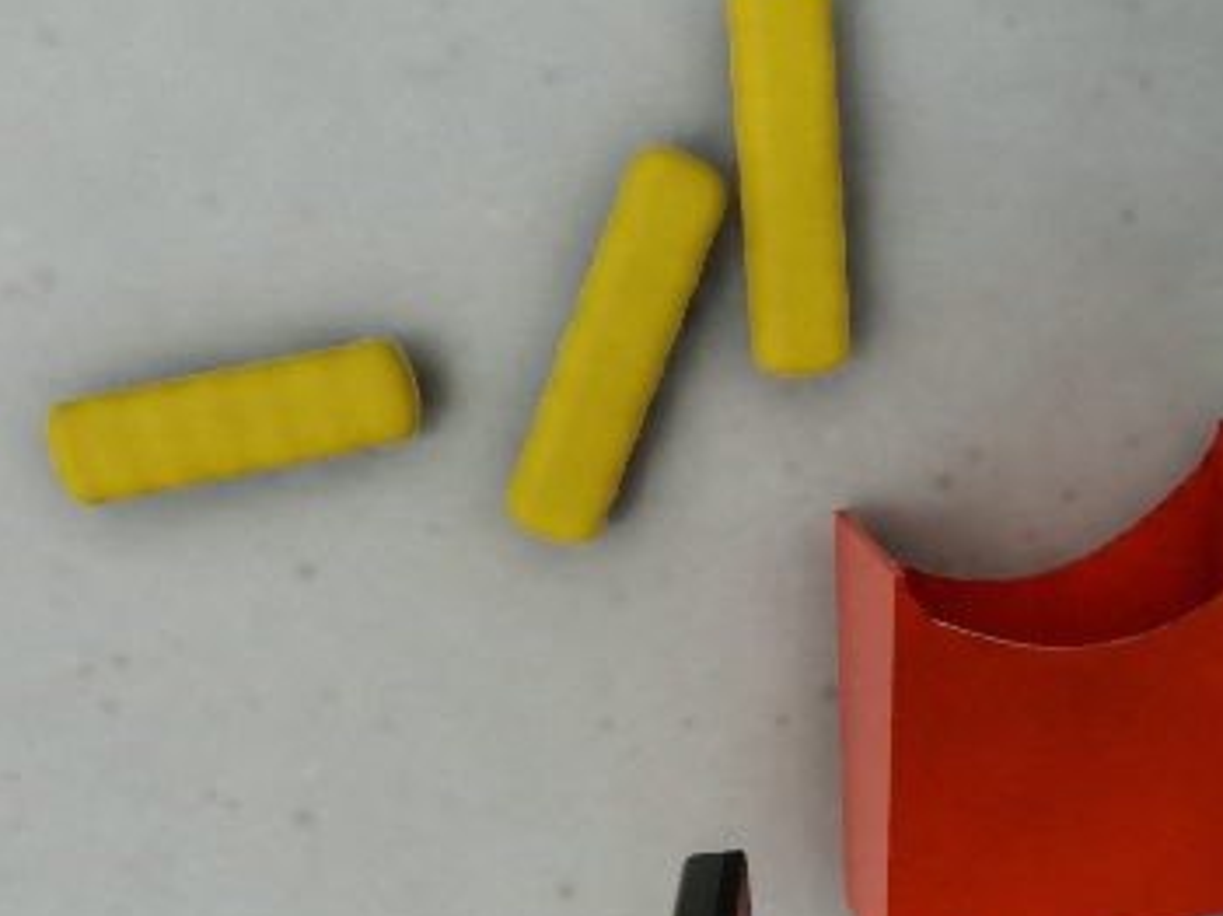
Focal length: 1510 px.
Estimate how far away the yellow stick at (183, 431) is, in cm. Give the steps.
Physical size ≈ 4.5 cm
Endpoints: (52, 458), (415, 386)
Size in pixels = √((415 - 52)² + (458 - 386)²) = 370 px
Distance from the camera = focal length · physical size / size in pixels = 1510 · 4.5 / 370 = 18.4 cm
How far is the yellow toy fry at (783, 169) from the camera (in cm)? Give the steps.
Physical size ≈ 1.3 cm
Endpoints: (741, 172), (837, 166)
Size in pixels = √((837 - 741)² + (172 - 166)²) = 96 px
Distance from the camera = focal length · physical size / size in pixels = 1510 · 1.3 / 96 = 20.4 cm
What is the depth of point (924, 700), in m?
0.198
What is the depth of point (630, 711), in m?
0.224
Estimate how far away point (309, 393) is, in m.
0.193
